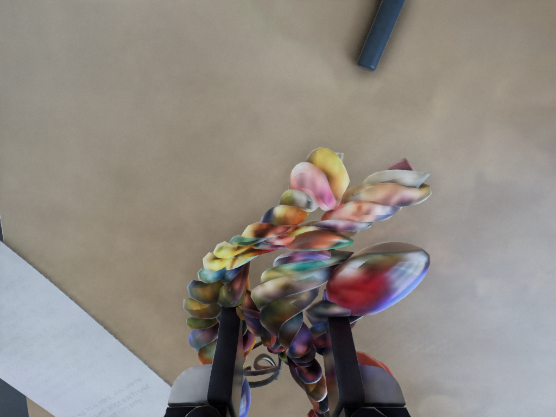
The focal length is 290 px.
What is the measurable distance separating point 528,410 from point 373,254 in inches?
9.25

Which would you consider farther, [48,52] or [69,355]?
[69,355]

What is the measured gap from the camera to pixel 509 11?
127 mm

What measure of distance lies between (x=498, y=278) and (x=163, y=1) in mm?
230

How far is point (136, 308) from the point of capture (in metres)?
0.184

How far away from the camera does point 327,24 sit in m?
0.130

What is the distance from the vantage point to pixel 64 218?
0.538 ft

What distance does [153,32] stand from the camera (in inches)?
5.19

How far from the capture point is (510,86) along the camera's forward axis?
0.137m

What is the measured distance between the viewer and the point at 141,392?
207 millimetres

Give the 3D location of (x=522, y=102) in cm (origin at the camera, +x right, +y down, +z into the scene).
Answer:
(11.8, -5.1, 13.9)

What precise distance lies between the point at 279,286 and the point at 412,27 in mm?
127

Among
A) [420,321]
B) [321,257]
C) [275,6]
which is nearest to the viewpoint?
[321,257]

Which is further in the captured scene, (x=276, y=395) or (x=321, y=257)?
(x=276, y=395)

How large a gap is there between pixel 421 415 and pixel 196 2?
0.294 m

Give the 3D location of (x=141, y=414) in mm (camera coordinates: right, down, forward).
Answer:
(-101, 154, 215)

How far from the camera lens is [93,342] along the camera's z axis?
0.192 m
